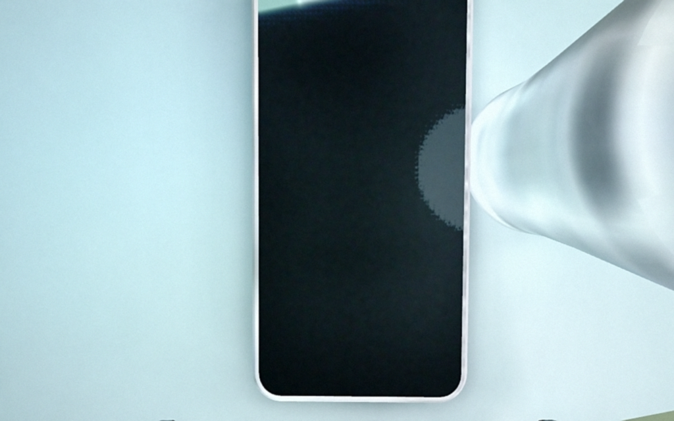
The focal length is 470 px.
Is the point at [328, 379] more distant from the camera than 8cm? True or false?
true

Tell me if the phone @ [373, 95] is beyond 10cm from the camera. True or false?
true

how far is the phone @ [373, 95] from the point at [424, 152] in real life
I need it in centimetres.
2.6

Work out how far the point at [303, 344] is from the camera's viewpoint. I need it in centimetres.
16.4

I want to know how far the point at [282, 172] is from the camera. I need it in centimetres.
16.2

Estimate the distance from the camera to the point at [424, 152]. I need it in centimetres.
16.2

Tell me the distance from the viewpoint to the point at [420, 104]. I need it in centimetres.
16.1

